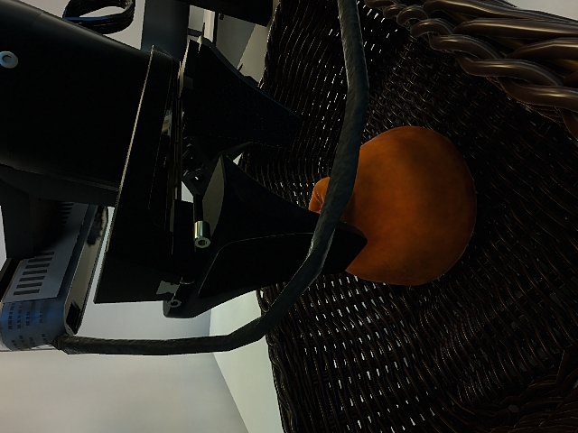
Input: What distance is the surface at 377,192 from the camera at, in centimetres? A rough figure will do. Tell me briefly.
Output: The camera is 17 centimeters from the surface at 377,192.
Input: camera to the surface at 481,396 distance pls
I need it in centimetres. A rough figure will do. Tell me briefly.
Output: That's 16 centimeters.
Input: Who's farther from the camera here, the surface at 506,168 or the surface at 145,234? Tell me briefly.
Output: That would be the surface at 506,168.
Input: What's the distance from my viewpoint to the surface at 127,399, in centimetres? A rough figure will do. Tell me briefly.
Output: Somewhere near 69 centimeters.
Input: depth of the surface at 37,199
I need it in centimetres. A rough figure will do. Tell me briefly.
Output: 14 centimeters.
